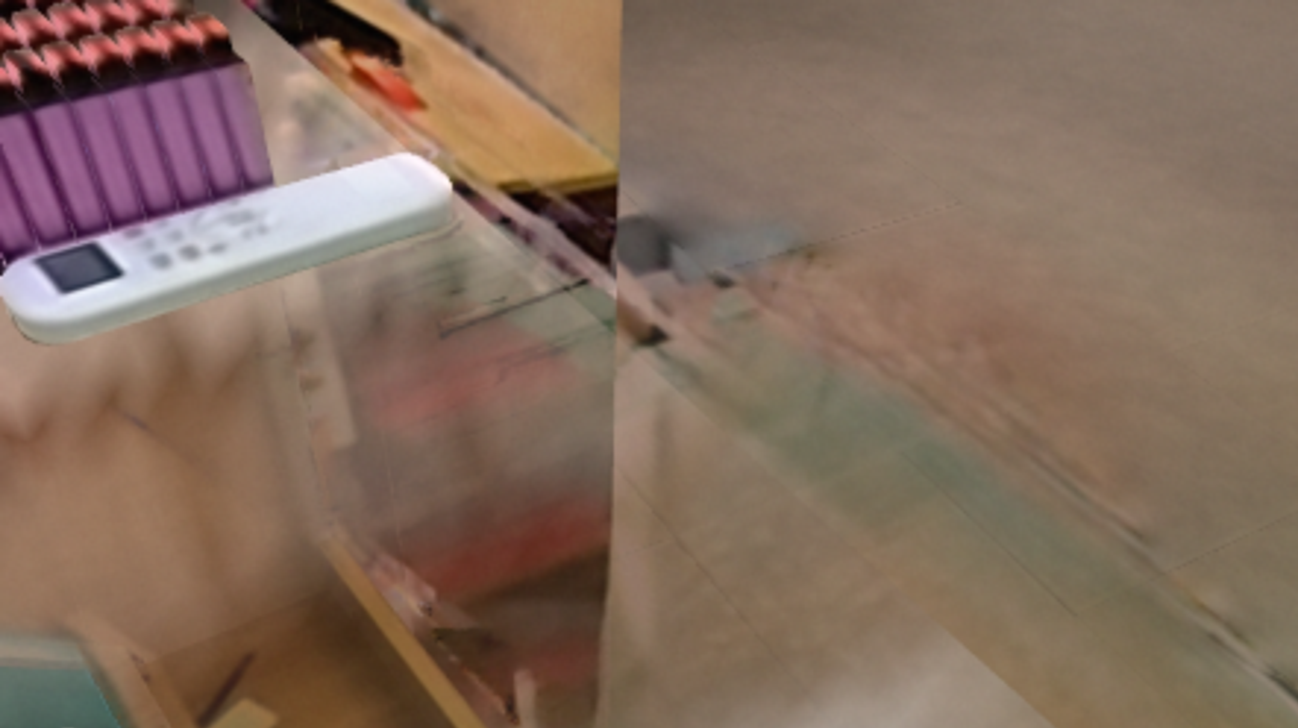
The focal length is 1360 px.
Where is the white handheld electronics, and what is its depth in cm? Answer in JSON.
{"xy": [397, 186], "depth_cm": 46.2}
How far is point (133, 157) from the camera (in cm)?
42.8
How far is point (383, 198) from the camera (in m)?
0.456
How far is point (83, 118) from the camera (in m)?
0.412
